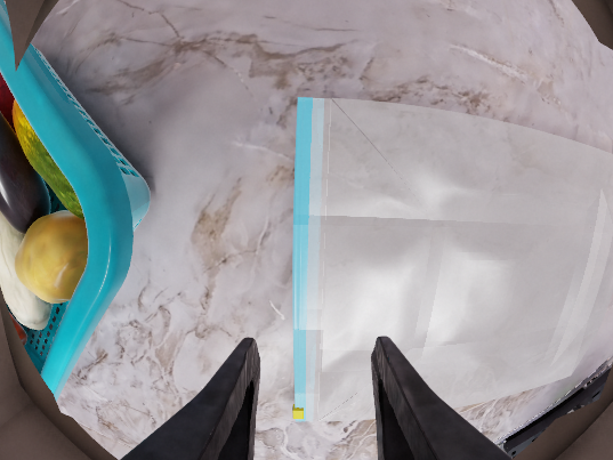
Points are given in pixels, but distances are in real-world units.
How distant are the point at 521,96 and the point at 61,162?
269 millimetres

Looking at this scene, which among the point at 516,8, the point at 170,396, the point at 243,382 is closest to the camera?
the point at 243,382

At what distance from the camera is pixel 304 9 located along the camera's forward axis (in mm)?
158

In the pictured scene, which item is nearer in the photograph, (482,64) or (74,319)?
(74,319)

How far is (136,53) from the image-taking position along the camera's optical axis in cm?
16.4

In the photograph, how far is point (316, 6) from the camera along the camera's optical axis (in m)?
0.157

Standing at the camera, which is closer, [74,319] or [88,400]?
[74,319]

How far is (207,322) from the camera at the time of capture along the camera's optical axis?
213mm

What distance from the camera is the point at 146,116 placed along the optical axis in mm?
176

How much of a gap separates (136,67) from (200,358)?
0.228 metres

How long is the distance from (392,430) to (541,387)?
31.4 cm

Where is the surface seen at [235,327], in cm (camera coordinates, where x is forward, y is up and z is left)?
(21.3, -7.2, 5.3)

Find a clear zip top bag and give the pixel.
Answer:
[441, 212]

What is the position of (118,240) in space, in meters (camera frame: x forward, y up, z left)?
(0.089, -0.003, 0.064)

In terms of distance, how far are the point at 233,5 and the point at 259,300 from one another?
0.673 feet

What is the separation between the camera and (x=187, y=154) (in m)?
0.183

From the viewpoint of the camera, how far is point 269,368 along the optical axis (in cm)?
22.3

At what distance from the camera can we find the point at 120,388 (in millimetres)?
237
